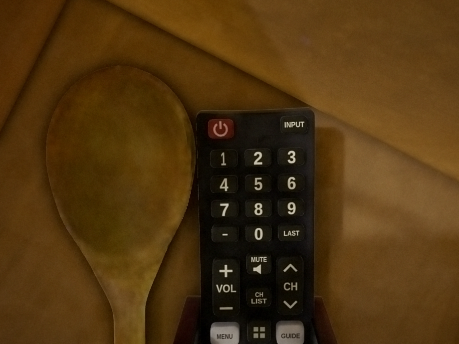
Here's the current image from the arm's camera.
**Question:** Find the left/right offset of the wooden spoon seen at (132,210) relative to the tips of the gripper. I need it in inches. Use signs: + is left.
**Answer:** 1.9

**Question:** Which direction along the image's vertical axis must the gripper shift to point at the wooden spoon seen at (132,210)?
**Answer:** up

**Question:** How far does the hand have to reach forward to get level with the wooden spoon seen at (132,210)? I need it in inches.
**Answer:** 0.3

